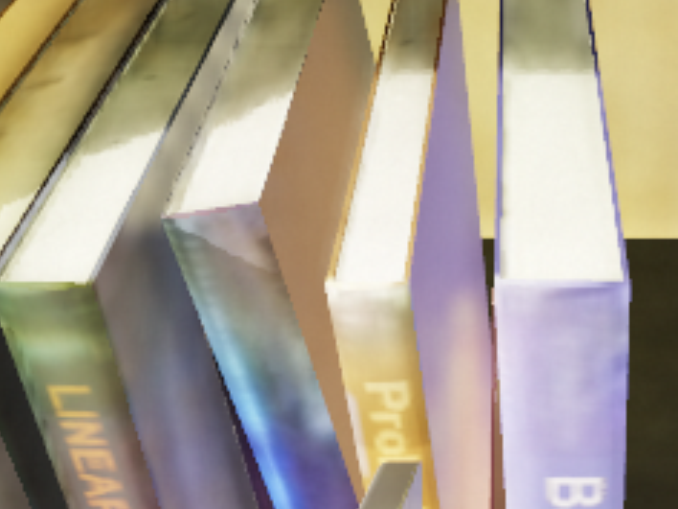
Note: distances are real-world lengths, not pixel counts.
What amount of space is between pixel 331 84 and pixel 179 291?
0.083m

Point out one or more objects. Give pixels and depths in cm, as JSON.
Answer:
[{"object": "purple-blue book", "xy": [570, 493], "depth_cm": 24.8}]

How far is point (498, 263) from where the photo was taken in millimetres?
227

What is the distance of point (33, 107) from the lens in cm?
31.7

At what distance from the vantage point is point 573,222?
0.239 meters

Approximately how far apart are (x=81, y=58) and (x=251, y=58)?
43mm

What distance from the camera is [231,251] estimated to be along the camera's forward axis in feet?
0.891

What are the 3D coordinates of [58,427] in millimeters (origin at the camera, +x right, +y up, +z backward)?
(-55, -35, -263)

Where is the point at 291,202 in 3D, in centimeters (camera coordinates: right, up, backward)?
(-1.0, 1.2, -29.1)

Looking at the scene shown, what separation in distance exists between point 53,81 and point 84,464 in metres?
0.106

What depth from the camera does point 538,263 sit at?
0.228 metres

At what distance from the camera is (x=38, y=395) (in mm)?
259

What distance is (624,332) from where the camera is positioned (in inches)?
8.83

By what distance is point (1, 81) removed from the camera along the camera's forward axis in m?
0.324
